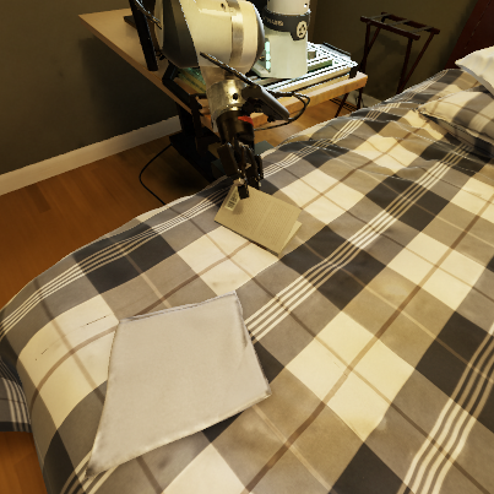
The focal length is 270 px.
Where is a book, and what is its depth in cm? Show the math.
Location: (277, 222)
Edges: (225, 198), (295, 236)
Size in the image = sqrt((295 - 225)**2 + (236 - 198)**2) = 80 px
Real size ~ 17.9 cm
Distance from the camera = focal length * real size / size in the image = 270 * 17.9 / 80 = 60.4 cm
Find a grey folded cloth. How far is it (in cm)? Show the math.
Location: (215, 356)
Edges: (130, 317), (181, 437)
Size in the image = sqrt((181 - 130)**2 + (437 - 317)**2) = 130 px
Real size ~ 20.2 cm
Distance from the camera = focal length * real size / size in the image = 270 * 20.2 / 130 = 42.0 cm
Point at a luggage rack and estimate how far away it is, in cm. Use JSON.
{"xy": [392, 28], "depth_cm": 157.0}
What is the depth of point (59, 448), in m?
0.371
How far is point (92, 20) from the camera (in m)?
1.182
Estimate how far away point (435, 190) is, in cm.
74.6
